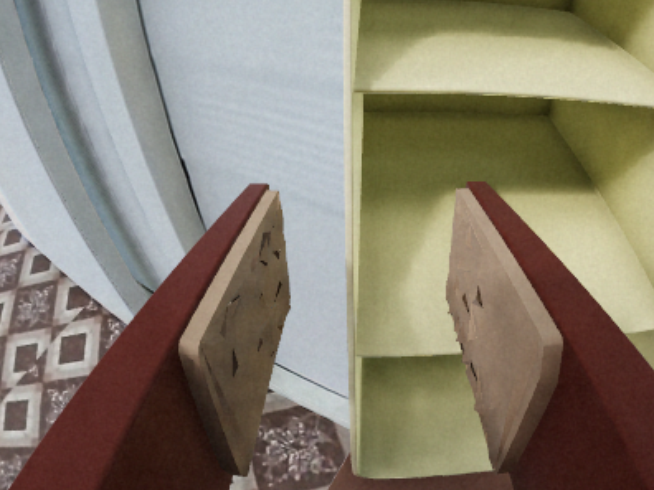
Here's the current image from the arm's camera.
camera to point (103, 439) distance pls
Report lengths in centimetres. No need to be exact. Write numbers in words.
Two centimetres

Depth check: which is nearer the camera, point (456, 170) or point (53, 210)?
Point (456, 170)

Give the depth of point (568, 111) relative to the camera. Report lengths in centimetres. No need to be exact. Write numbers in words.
Fourteen centimetres

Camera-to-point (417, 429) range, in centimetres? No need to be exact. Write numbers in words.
Twelve centimetres

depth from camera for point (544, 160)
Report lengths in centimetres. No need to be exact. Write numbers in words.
Thirteen centimetres

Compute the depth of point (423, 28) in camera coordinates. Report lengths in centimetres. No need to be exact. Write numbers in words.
Ten centimetres

